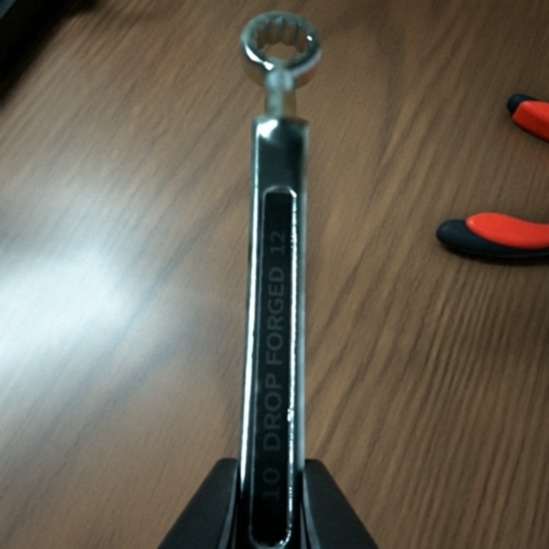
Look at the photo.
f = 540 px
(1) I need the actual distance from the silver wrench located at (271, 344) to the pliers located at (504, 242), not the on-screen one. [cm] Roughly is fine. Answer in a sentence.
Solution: The silver wrench located at (271, 344) and the pliers located at (504, 242) sit about 18 centimetres from each other.
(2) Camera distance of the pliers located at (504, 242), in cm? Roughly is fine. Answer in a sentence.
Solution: The pliers located at (504, 242) sit 24 centimetres from the camera.
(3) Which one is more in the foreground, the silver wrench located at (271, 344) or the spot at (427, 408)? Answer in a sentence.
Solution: Between the silver wrench located at (271, 344) and the spot at (427, 408), the one more in the foreground is the silver wrench located at (271, 344).
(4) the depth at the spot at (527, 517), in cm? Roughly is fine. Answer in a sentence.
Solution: Measured from the camera, the spot at (527, 517) is 21 centimetres away.
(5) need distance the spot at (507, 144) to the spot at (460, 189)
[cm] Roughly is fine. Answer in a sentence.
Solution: As the crow flies, the spot at (507, 144) to the spot at (460, 189) is 4 centimetres.
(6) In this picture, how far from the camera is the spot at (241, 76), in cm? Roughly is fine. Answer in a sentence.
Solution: The photo places the spot at (241, 76) at a depth of 29 centimetres.
